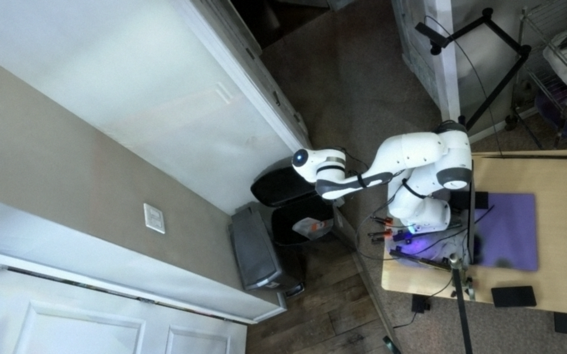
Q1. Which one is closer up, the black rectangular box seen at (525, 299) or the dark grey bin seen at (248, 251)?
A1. the black rectangular box

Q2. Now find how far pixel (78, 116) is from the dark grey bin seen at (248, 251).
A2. around 1.16 metres

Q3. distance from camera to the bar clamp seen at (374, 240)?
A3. around 1.96 metres

